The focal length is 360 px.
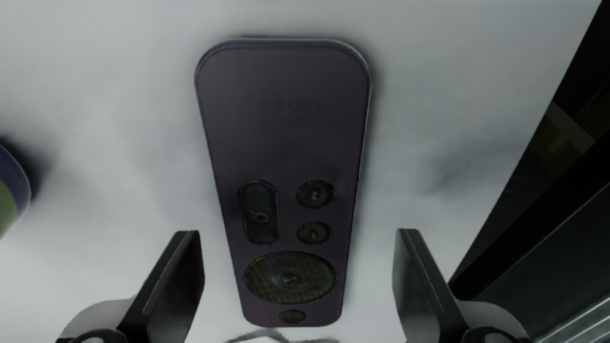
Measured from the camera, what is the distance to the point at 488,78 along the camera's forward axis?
100mm

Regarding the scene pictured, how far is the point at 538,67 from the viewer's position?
98 millimetres

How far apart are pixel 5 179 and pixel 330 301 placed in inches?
5.03

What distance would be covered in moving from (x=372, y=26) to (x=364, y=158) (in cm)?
4.3

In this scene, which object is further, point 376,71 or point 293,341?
point 293,341

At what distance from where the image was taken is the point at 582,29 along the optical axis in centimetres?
9.2

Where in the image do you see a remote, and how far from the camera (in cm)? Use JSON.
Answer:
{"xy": [305, 147], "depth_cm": 10.6}

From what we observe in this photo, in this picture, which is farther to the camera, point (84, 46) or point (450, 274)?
point (450, 274)

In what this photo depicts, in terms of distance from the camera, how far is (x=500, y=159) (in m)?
0.119

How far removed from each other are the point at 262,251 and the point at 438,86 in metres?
0.084

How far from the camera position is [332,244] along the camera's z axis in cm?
13.5

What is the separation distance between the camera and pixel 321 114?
9.9cm

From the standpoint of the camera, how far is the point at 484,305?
0.081 m

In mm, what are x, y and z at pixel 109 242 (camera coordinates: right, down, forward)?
(-79, 29, 146)

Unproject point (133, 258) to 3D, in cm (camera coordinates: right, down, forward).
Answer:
(-7.3, 3.7, 15.3)

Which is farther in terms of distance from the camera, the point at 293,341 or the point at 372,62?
the point at 293,341

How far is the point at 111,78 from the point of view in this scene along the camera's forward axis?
99 millimetres

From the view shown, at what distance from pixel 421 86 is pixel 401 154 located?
24 millimetres
